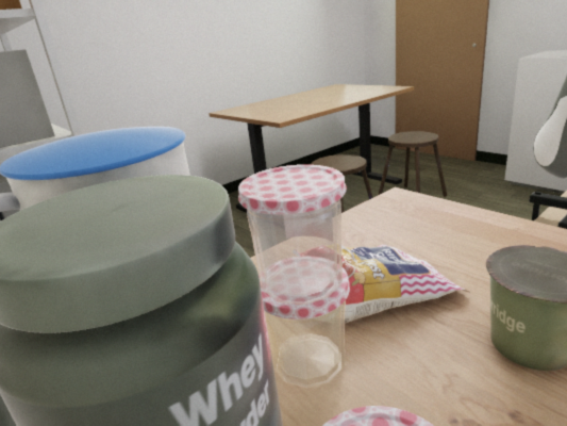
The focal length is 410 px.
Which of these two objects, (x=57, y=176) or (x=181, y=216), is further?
(x=57, y=176)

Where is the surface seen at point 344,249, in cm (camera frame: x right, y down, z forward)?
(7.1, 4.3, 47.7)

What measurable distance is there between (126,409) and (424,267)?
38.6 centimetres

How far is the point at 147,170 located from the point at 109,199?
0.199 feet

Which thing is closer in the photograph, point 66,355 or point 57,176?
point 66,355

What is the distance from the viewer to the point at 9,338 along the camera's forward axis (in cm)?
15.9

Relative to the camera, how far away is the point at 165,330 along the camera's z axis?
15.4cm

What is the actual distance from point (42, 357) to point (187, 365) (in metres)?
0.052

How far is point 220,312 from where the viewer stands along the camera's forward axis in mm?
167

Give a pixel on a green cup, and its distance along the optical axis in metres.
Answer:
[523,277], 0.354 metres

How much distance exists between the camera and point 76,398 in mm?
144

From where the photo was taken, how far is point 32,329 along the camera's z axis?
14.3 centimetres

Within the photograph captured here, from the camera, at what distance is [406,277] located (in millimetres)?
443

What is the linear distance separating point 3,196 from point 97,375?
17.0 centimetres

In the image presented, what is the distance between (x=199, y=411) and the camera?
0.536 feet

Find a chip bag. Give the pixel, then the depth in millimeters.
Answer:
(392,285), 435 millimeters

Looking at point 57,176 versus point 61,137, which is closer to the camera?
point 57,176

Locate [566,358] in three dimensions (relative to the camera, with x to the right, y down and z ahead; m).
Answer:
(0.249, 0.128, 0.355)

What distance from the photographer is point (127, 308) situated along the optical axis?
0.470 ft
